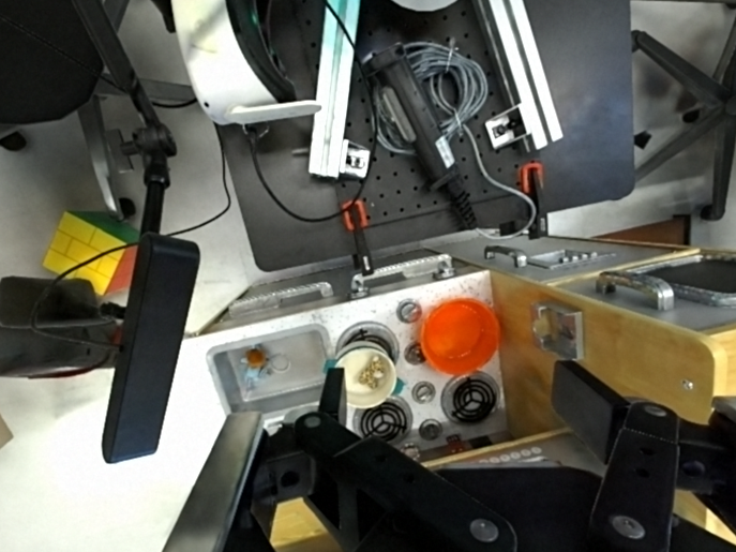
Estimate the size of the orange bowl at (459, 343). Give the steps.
Actual size ≈ 15.5 cm
Opposite edges: (421, 336), (500, 336)
Apparent size = 500 - 421 = 79 px
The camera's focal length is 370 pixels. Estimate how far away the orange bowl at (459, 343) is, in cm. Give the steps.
Depth = focal length · actual size / apparent size = 370 · 15.5 / 79 = 72.6 cm
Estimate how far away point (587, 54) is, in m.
0.520
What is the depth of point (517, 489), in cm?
8.3
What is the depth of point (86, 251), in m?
1.043
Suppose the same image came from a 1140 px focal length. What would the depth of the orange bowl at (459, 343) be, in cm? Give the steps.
Depth = focal length · actual size / apparent size = 1140 · 15.5 / 79 = 223.7 cm
